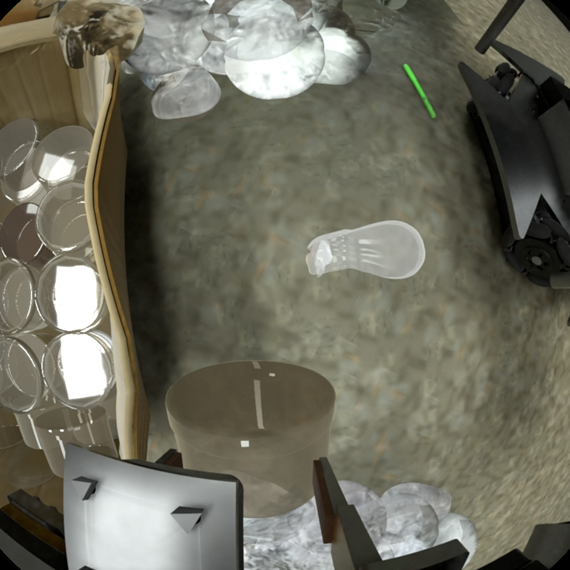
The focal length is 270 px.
Could you tell me how far apart point 304,320 and point 463,209 really are in cm? Round it. Say it as you would aloud.
Thirty-two centimetres.
Point 224,70 is how far from the camera in cm? Round it. Say it as you would aloud.
Thirty-four centimetres.
Which is closest to the camera between point 86,182 and point 463,209?
Point 86,182.
At what distance from the camera does point 148,398 appear in cm? Round it. Say it as you would aloud.
Thirty-six centimetres.
Distance of point 402,337 relative to point 86,182 in cm? Round it. Say it as you would aloud.
Forty centimetres.
